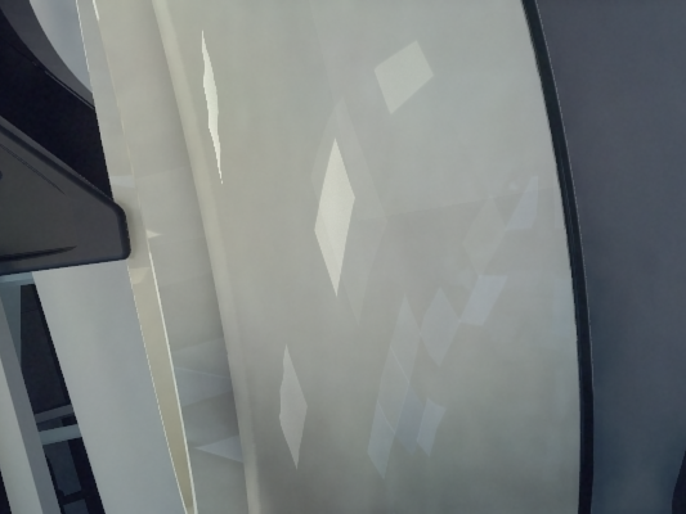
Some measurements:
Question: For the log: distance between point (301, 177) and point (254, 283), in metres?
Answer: approx 0.014 meters

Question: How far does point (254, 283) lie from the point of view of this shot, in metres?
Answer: Somewhere near 0.088 meters.

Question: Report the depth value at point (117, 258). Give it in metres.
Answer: I'd estimate 0.201 meters.

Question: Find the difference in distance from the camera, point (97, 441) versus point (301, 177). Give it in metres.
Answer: My estimate is 0.526 meters.

